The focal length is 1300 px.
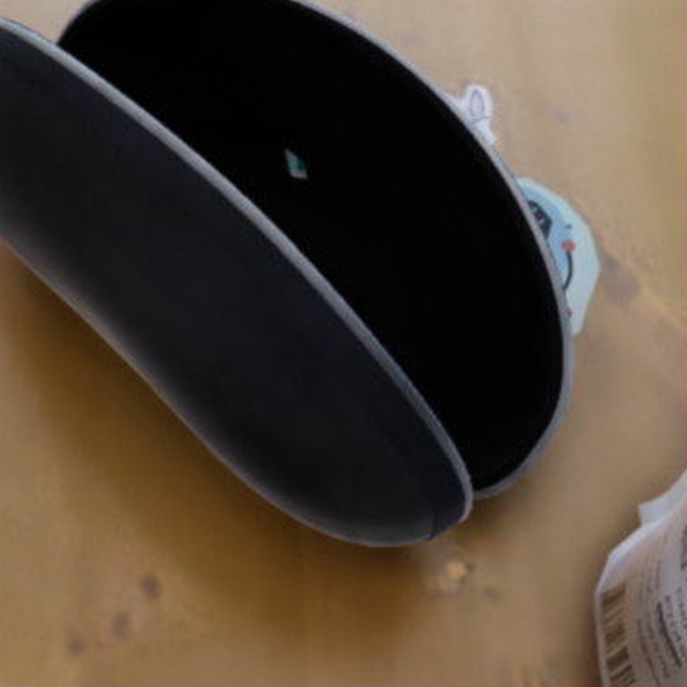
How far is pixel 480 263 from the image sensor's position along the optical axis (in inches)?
12.71

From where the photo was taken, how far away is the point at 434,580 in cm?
29.1

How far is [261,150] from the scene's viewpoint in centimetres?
35.4

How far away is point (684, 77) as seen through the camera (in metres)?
0.386

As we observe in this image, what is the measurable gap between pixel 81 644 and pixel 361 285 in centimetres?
11.2

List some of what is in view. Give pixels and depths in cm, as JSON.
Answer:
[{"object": "black case", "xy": [303, 323], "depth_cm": 23.9}]

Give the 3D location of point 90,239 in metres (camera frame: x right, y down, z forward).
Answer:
(-0.049, -0.020, 0.252)

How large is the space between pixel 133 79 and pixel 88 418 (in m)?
0.097

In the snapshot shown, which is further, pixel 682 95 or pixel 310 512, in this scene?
pixel 682 95

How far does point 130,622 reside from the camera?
0.280 meters

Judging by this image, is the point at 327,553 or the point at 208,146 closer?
the point at 327,553

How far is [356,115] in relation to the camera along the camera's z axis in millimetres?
334

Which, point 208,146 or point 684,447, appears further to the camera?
point 208,146

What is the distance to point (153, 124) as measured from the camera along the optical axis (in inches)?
9.82

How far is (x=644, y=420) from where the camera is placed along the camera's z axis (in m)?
0.319

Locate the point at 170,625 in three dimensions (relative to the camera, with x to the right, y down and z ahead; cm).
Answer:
(-3.7, 6.0, 28.1)

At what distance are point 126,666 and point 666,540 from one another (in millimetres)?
115

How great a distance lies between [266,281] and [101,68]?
0.129 meters
